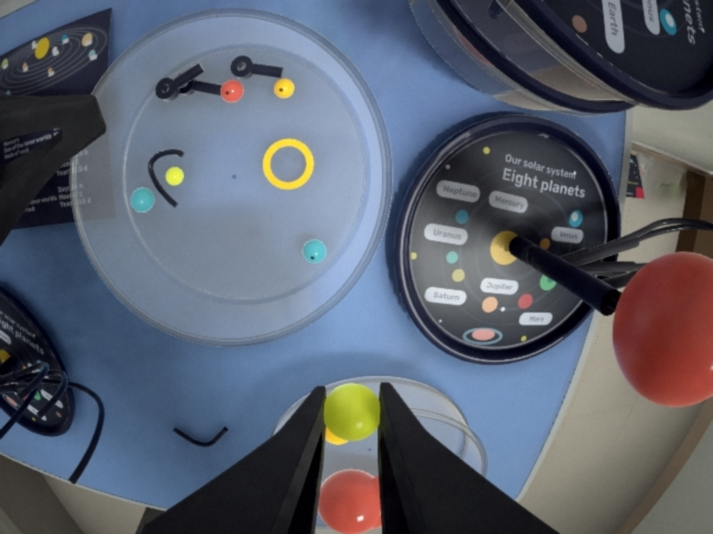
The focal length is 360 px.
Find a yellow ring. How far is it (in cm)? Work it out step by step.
Pixel: (298, 145)
Edges: (262, 164), (313, 164)
Size in pixels = 313 − 262 = 51 px
Real size ≈ 2.1 cm
Distance = focal length × real size ÷ size in pixels = 360 × 2.1 ÷ 51 = 14.8 cm
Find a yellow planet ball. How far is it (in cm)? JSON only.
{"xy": [353, 414], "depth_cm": 9.6}
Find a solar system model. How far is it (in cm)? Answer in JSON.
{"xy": [482, 217], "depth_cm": 15.5}
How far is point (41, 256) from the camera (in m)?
0.148
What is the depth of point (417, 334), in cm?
17.4
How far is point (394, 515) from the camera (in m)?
0.079
